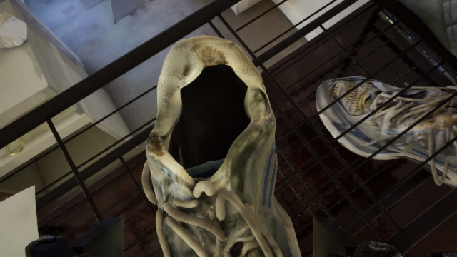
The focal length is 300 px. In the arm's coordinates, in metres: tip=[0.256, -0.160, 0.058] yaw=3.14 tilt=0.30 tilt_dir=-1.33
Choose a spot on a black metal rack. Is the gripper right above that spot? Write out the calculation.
Black metal rack: at (41, 114)
Where the gripper would land: (222, 229)
Gap right in the image ≈ -0.187 m
Gap up in the image ≈ 0.106 m
Image right, in the arm's axes = (cos(yaw), sin(yaw)) = (cos(3.14), sin(3.14)) = (-1.000, 0.002)
Image up, in the arm's axes = (-sin(yaw), cos(yaw)) = (-0.002, -1.000)
Move = gap right × image right + gap up × image up = -0.187 × (-1.000, 0.002) + 0.106 × (-0.002, -1.000) = (0.187, -0.106) m
Goal = tip + move = (0.256, -0.160) + (0.187, -0.106) = (0.443, -0.266) m
Length of the move = √(0.187² + (-0.106)²) = 0.215 m
Lined up (within 0.02 m)? 0.215 ≥ 0.02, so no
